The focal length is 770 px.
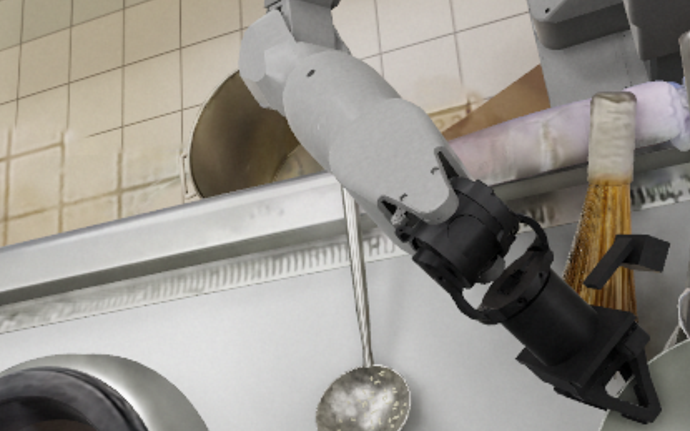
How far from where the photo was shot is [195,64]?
89.45 inches

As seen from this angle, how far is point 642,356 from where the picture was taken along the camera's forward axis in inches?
22.98

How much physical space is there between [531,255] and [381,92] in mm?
215

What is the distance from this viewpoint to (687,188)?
0.933 meters

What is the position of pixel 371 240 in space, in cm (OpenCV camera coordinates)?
(3.7, 3.5, 107.6)

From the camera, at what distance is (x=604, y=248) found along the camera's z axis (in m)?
0.866

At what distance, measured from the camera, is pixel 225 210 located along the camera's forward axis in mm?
1114

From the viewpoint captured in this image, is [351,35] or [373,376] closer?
[373,376]

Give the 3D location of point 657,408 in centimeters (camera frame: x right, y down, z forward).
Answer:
(24.9, 15.3, 60.0)

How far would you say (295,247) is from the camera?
1.121 metres

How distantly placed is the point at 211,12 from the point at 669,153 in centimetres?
167.5

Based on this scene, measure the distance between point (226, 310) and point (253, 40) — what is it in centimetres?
42.3

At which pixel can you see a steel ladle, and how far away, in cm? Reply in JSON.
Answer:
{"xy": [373, 406], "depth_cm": 99.2}

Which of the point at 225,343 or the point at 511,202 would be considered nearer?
the point at 511,202

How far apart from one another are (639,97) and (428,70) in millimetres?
1124

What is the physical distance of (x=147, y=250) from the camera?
114.6 cm

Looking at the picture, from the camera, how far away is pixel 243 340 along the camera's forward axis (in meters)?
1.107

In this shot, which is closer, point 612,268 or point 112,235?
point 612,268
